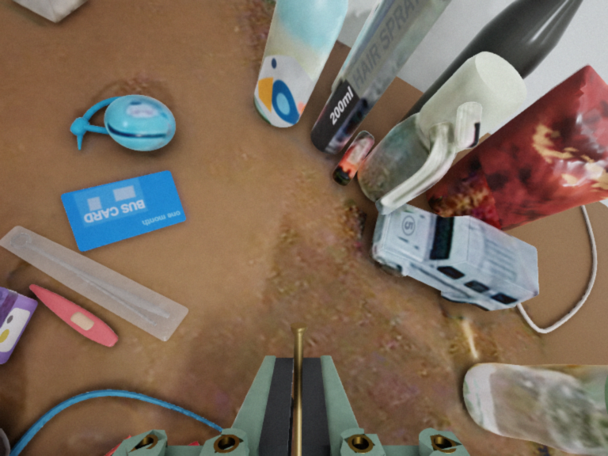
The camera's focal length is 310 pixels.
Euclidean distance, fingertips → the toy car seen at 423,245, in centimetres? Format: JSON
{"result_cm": 21.9}
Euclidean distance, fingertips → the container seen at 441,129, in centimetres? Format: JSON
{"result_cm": 20.0}
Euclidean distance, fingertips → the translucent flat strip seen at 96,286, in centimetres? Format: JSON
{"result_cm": 19.4}
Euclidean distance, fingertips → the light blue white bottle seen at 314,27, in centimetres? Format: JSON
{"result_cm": 25.8}
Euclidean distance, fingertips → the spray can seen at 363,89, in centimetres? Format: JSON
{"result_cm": 25.0}
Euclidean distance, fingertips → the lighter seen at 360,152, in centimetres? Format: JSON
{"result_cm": 28.7}
